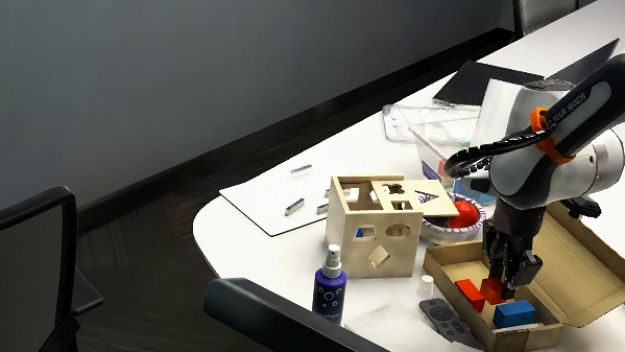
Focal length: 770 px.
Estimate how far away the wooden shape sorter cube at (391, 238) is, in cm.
145.9
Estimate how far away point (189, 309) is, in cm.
254.8
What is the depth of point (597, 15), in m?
2.804
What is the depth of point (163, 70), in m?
2.905
